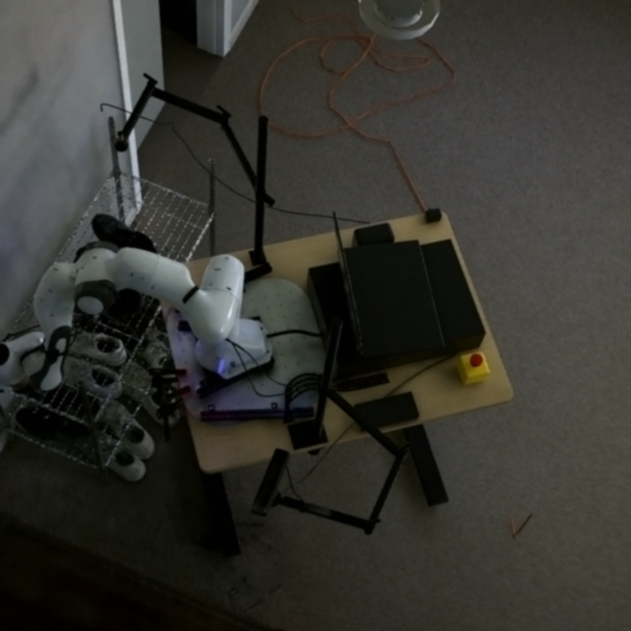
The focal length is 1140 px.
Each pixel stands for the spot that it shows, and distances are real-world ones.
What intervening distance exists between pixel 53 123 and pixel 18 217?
0.312 metres

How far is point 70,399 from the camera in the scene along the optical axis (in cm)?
404.0

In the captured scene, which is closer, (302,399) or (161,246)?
(302,399)

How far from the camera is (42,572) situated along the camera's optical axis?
400.7cm

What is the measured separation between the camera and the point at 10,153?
10.909 ft

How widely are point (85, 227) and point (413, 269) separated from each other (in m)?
1.378

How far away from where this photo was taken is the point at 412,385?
3414mm

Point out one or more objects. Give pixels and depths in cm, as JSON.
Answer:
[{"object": "wire shoe rack", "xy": [87, 414], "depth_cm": 357.3}, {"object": "dark rail", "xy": [245, 412], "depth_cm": 331.2}, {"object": "black box", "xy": [381, 283], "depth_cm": 340.9}]

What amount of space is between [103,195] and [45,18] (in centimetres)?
110.8

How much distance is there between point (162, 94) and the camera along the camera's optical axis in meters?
3.344

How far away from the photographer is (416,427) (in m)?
4.292

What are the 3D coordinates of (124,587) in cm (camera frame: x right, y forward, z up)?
(-67.1, 400.4, -95.6)

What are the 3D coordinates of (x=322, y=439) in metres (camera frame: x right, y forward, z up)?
(0.020, 3.312, -0.361)

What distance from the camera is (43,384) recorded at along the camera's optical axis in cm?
322.7

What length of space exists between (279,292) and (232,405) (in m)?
0.400

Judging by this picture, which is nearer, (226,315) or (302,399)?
(226,315)

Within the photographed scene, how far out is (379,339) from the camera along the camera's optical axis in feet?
10.905

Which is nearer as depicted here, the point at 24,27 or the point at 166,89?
the point at 24,27
